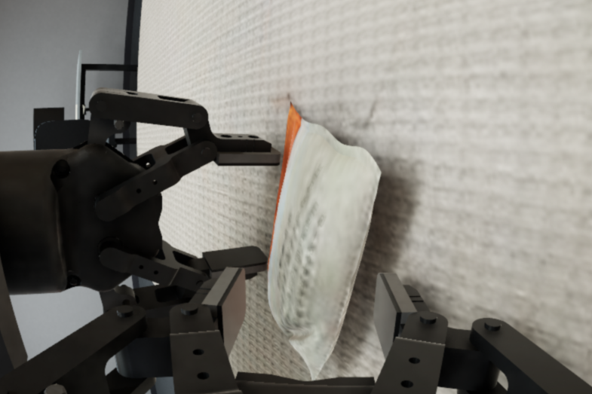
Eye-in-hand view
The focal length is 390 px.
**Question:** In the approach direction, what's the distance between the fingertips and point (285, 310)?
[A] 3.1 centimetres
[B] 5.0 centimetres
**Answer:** A

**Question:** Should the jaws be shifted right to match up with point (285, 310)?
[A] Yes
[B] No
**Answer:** B

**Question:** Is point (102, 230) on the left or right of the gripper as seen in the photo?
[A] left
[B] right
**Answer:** A

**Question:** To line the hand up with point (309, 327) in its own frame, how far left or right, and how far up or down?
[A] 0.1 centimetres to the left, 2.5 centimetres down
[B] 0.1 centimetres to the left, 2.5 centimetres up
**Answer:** A

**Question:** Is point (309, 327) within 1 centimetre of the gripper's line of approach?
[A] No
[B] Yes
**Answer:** A

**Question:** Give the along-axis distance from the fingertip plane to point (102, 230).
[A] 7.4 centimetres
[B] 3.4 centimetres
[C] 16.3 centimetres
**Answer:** B

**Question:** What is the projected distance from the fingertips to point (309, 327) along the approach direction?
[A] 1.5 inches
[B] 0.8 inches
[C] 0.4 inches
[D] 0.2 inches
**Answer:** B

